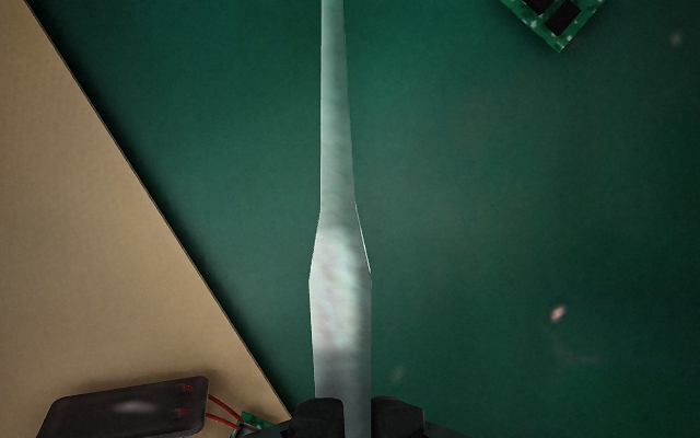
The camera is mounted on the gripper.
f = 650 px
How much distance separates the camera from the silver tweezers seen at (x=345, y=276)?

about 102 millimeters

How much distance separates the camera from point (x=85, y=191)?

about 216 millimeters

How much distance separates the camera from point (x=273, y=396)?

about 224 millimeters

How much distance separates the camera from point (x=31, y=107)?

about 213 millimeters

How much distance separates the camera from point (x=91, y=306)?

about 220 millimeters

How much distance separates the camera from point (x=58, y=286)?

about 219 millimeters

